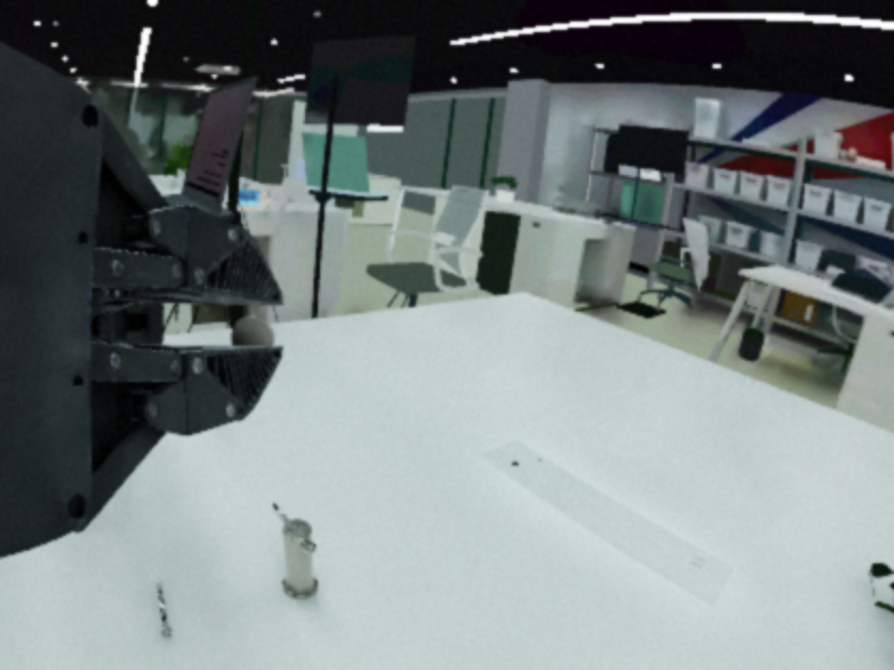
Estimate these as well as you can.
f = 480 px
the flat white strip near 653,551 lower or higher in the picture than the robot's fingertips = Lower.
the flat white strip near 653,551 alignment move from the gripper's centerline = Right by 25.3 centimetres, down by 20.0 centimetres.
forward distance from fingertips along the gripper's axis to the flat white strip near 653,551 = 20.4 centimetres.
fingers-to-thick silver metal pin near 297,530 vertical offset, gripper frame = Down by 12.8 centimetres.
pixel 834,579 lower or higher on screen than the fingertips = Lower.
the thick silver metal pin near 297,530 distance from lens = 26.9 centimetres.
